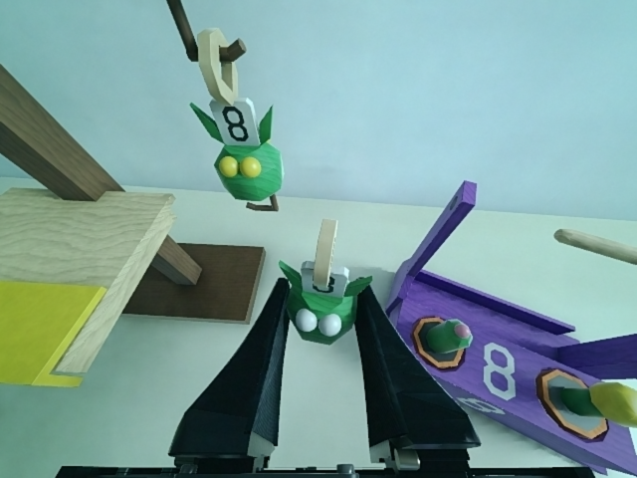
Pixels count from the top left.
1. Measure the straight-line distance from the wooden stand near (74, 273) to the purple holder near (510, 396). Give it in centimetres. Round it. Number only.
31
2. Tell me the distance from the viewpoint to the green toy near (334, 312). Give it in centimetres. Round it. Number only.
10
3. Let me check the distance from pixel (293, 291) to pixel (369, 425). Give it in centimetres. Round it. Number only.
7
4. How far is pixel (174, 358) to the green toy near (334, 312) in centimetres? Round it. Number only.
23
